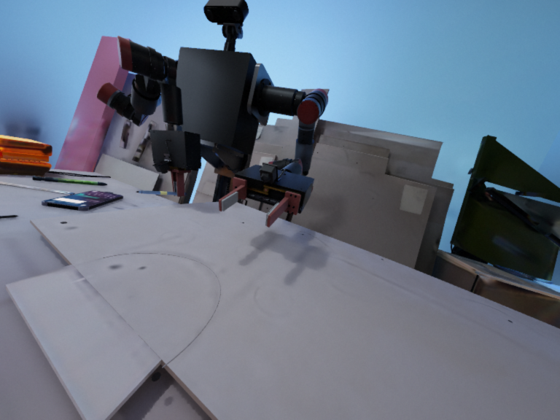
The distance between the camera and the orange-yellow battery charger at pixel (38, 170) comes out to 52.5cm.
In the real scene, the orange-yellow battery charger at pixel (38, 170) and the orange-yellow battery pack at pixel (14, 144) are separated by 7.8cm, point to point.
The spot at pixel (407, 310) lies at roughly 28.0cm from the camera.
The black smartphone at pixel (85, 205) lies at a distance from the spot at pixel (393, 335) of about 66.3cm.
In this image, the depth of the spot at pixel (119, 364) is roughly 13.2cm.
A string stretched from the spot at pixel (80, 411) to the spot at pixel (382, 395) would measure 22.8cm.
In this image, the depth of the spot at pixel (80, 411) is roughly 10.7cm.
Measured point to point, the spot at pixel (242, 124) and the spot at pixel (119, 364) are 65.1cm apart.
